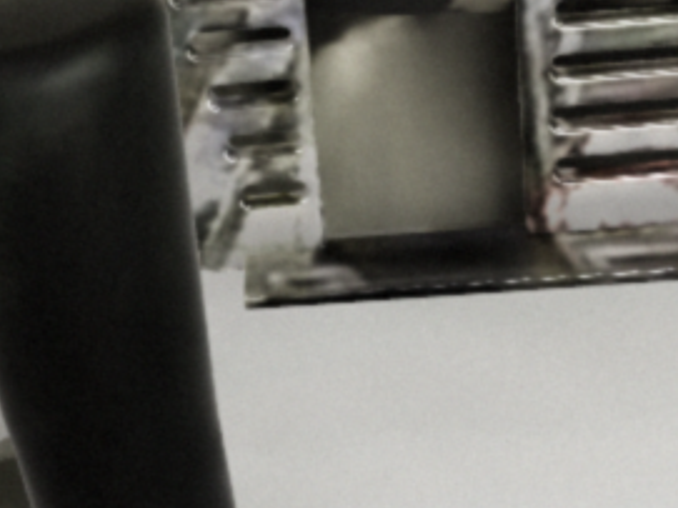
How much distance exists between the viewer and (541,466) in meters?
0.47

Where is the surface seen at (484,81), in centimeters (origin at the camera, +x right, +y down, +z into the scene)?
(2.9, -3.5, 38.6)

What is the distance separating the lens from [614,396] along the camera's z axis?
0.46m

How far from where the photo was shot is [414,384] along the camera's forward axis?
0.46 meters

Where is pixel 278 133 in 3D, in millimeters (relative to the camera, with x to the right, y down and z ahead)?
(-12, -25, 392)

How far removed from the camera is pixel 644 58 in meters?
0.38

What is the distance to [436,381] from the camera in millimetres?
458

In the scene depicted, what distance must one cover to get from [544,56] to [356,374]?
116 millimetres

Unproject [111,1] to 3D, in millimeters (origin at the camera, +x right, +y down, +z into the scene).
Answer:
(-25, -27, 208)

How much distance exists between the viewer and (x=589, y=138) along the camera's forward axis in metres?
0.38

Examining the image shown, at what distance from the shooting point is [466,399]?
0.46 m

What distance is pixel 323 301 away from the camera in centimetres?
38.4

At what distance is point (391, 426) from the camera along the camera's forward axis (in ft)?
1.52
